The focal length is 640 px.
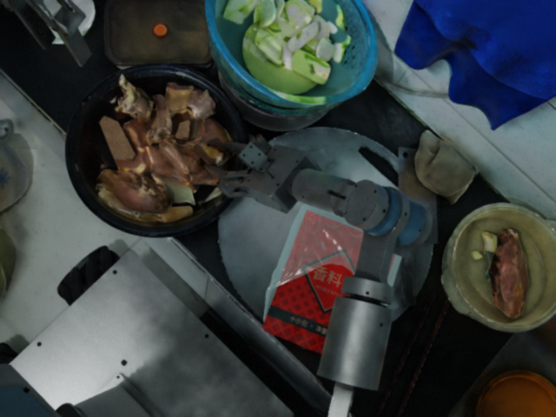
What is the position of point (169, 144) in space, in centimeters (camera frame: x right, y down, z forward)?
(-17.8, -10.5, 105.5)

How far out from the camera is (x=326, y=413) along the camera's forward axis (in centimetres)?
152.3

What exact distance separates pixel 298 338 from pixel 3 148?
1072 mm

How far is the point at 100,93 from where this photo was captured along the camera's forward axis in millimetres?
1059

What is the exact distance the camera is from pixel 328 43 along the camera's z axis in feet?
3.48

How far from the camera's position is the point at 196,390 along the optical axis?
148.2 centimetres

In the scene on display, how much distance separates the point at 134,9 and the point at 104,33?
0.226 ft

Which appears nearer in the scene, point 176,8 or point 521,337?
point 176,8

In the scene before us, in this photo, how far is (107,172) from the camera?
1.06 metres

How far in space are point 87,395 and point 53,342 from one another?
0.14m

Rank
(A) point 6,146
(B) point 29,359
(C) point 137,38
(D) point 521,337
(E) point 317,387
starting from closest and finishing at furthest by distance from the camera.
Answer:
(C) point 137,38
(E) point 317,387
(D) point 521,337
(B) point 29,359
(A) point 6,146

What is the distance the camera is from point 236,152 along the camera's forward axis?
1045mm

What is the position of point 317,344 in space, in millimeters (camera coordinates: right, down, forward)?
(64, 219, 1032)

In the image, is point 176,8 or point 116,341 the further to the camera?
point 116,341

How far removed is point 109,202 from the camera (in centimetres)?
103.8

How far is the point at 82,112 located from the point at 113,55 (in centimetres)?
11.6

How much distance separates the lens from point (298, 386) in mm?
1536
